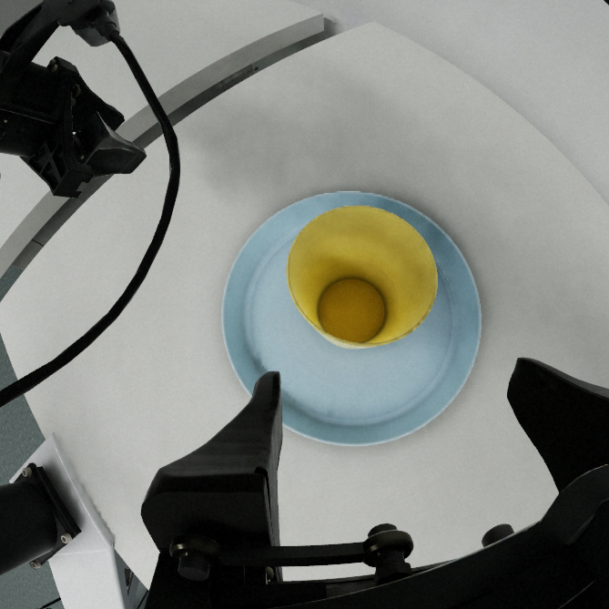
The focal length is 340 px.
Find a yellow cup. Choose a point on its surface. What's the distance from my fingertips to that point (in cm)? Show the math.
Where the fingertips would meet: at (411, 385), depth ≈ 12.3 cm
Yellow cup: at (339, 288), depth ≈ 24.5 cm
Ahead = object depth - fingertip depth = 24.5 - 12.3 = 12.2 cm
Right of the fingertips ≈ -1.1 cm
Down from the fingertips ≈ -5.8 cm
Total distance = sqrt(ahead^2 + right^2 + down^2) = sqrt(12.2^2 + (-1.1)^2 + (-5.8)^2) = 13.6 cm
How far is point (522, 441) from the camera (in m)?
0.219
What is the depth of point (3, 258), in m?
0.313
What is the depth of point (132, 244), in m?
0.275
